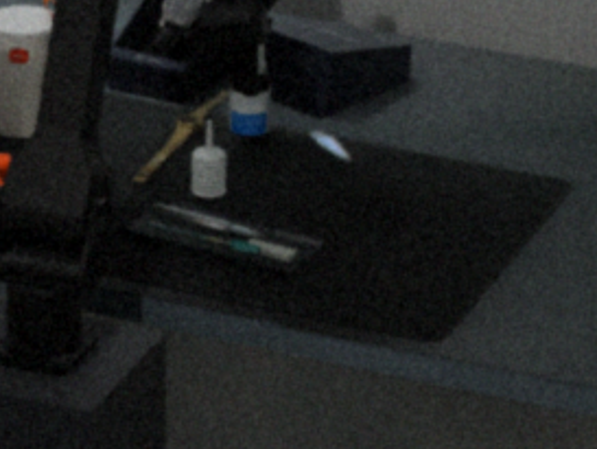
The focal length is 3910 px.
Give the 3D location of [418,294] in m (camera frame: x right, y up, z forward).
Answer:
(0.095, -0.055, 3.079)

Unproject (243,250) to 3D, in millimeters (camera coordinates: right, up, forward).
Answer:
(-44, -21, 3125)

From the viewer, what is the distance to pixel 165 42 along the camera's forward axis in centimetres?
341.0

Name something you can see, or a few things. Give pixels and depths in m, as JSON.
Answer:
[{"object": "navy watch box lid", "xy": [353, 60], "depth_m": 3.390}, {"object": "gold bracelet watch", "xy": [186, 128], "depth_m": 3.339}]

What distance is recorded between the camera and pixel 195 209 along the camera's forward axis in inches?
125.85

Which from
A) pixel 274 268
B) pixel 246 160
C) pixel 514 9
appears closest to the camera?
pixel 274 268

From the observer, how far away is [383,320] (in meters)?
3.037

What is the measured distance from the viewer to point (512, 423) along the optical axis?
368.9 cm

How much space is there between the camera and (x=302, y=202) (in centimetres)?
322.6

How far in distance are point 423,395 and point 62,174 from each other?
0.861 metres

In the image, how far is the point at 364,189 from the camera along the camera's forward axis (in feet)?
10.668

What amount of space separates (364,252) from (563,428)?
587mm

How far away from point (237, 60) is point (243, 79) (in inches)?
0.82

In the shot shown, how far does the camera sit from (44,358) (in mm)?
2948

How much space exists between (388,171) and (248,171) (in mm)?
117

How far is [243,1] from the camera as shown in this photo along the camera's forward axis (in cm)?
318.7

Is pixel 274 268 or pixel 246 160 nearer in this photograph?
pixel 274 268
